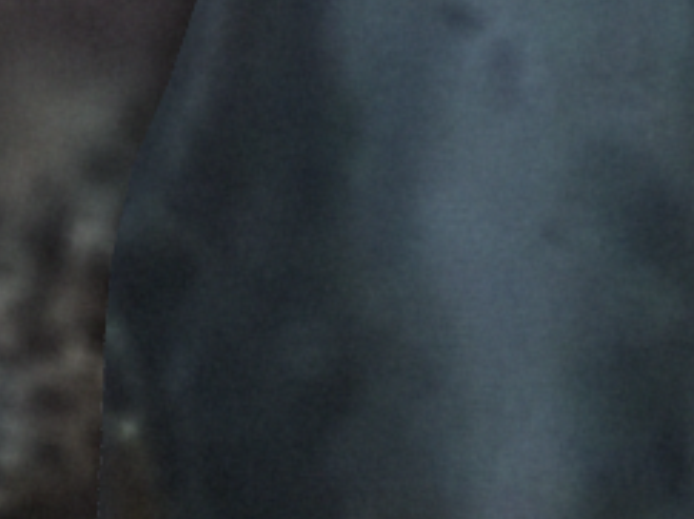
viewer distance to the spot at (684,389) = 193 millimeters
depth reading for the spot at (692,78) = 173 millimeters
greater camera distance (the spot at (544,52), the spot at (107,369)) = The spot at (107,369)
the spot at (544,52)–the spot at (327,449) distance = 56 millimeters
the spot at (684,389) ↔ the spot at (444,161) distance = 39 millimeters
